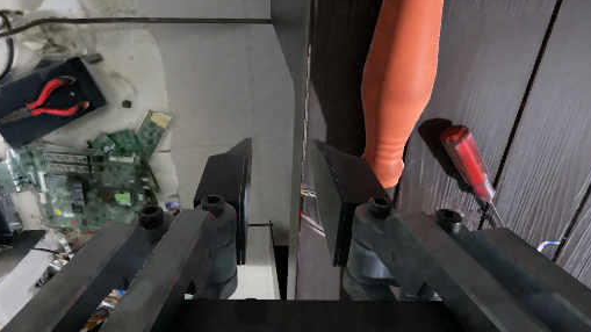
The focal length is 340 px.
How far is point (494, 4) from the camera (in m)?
0.156
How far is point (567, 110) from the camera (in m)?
0.177
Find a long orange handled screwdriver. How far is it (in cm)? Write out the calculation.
Location: (402, 28)
Edges: (365, 62), (434, 79)
Size in the image = sqrt((434 - 365)^2 + (79 - 62)^2) = 71 px
Actual size: about 3.0 cm
Distance from the camera = focal length * actual size / size in the image = 340 * 3.0 / 71 = 14.4 cm
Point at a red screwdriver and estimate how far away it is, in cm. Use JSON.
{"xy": [459, 149], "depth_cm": 17.4}
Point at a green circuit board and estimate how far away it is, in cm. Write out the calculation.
Location: (100, 175)
Edges: (31, 182), (146, 199)
Size in the image = sqrt((146 - 31)^2 + (199 - 182)^2) = 116 px
Actual size: about 20.8 cm
Distance from the camera = focal length * actual size / size in the image = 340 * 20.8 / 116 = 61.0 cm
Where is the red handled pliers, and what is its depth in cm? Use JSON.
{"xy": [72, 112], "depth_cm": 49.6}
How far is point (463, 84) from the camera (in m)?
0.172
